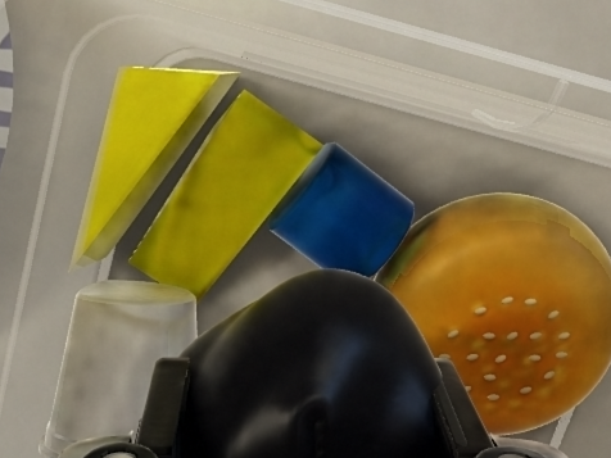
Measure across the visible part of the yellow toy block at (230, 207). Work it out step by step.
Actual size ≈ 2.5 cm
Endpoints: (184, 171), (256, 228)
Size in pixels = sqrt((256 - 184)^2 + (228 - 171)^2) = 92 px
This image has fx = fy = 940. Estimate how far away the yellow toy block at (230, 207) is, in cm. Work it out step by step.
Distance from the camera = focal length * actual size / size in pixels = 940 * 2.5 / 92 = 25.5 cm
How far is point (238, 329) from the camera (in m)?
0.16
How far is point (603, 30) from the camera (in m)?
0.26
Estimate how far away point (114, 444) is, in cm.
13.9
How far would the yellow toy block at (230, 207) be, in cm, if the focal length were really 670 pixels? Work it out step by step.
Distance from the camera = focal length * actual size / size in pixels = 670 * 2.5 / 92 = 18.2 cm
